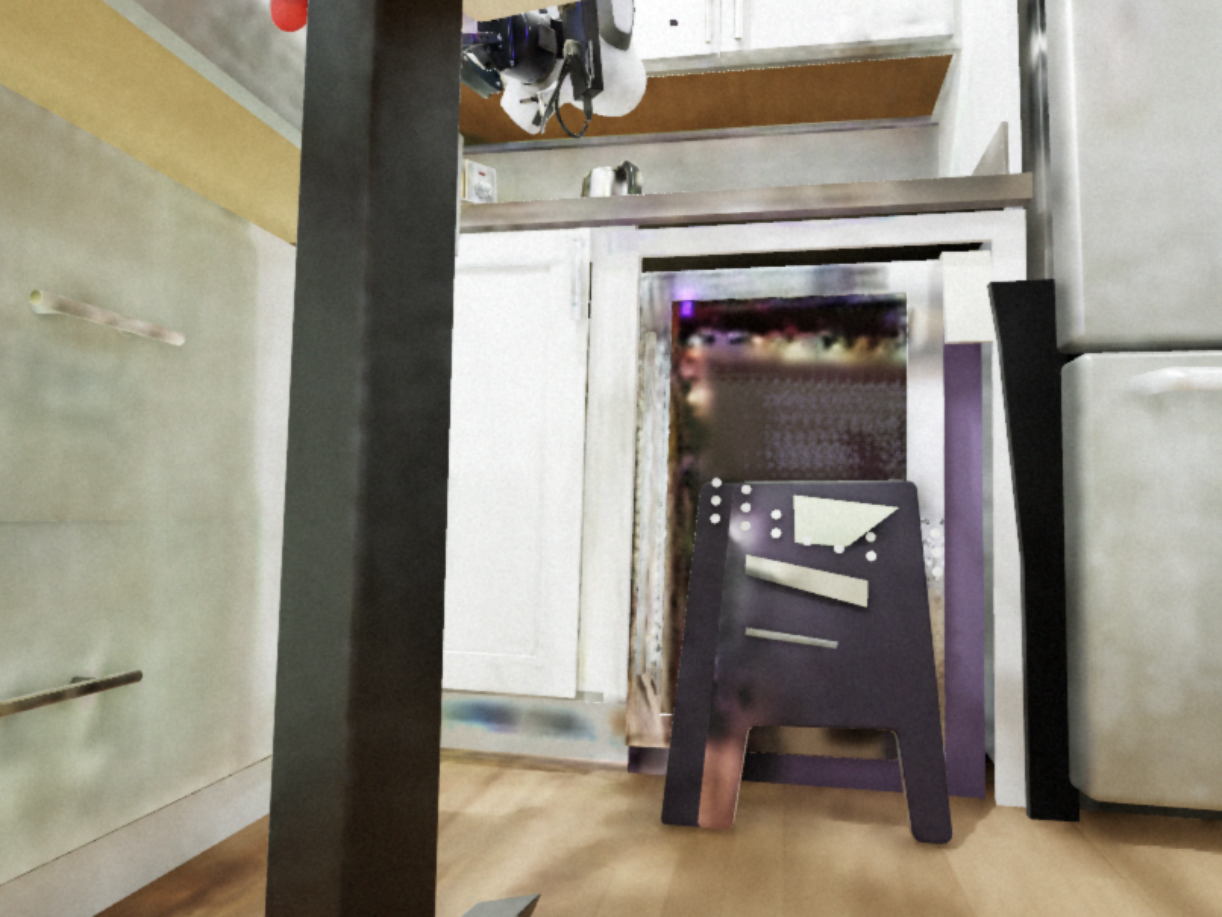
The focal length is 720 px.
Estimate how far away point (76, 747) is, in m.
0.603
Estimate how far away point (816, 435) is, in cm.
109.6
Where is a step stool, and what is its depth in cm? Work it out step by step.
Position in the image: (831, 604)
Edge pixels: (682, 645), (935, 663)
Size in the image = sqrt((935 - 682)**2 + (663 - 645)**2) = 254 px
True size ~ 33.9 cm
Distance = focal length * true size / size in the image = 720 * 33.9 / 254 = 96.1 cm
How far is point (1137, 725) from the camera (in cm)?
90.5
